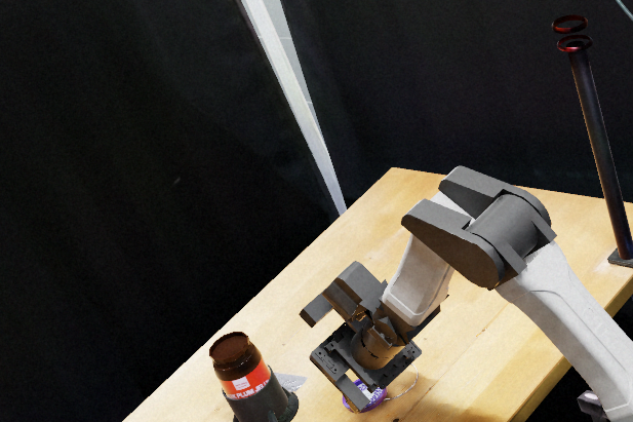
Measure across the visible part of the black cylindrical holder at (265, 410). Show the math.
Physical size: about 9.4 cm
Edges: (228, 405), (292, 418)
Size in the image = sqrt((292 - 228)^2 + (418 - 405)^2) = 65 px
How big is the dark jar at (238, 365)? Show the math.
Physical size: about 9.6 cm
Edges: (223, 334), (253, 394)
Size in the image = sqrt((253 - 223)^2 + (394 - 334)^2) = 67 px
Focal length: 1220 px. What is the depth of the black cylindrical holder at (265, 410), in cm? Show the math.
Depth = focal length * physical size / size in the image = 1220 * 9.4 / 65 = 176.4 cm
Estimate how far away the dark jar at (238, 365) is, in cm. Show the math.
Depth = focal length * physical size / size in the image = 1220 * 9.6 / 67 = 174.8 cm
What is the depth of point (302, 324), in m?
1.928
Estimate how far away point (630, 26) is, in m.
1.811
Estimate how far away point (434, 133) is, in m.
2.129
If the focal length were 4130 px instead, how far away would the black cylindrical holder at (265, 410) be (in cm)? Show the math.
Depth = focal length * physical size / size in the image = 4130 * 9.4 / 65 = 597.3 cm
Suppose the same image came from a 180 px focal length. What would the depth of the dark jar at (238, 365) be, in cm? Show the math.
Depth = focal length * physical size / size in the image = 180 * 9.6 / 67 = 25.8 cm
